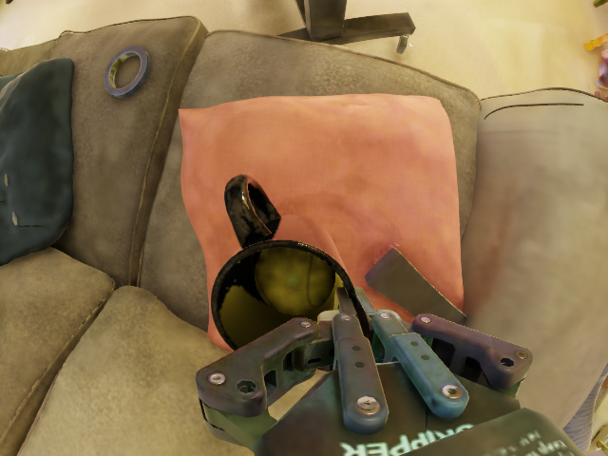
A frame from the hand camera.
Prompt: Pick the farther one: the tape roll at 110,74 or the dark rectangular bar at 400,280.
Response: the tape roll

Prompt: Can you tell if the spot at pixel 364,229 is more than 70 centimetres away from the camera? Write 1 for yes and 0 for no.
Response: 0

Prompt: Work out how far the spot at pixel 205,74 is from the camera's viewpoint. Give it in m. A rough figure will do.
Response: 0.45 metres

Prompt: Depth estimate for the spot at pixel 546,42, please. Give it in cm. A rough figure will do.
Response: 69 centimetres

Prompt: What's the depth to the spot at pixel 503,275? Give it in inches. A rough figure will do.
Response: 12 inches

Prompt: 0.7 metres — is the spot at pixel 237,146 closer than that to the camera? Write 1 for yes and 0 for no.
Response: 1

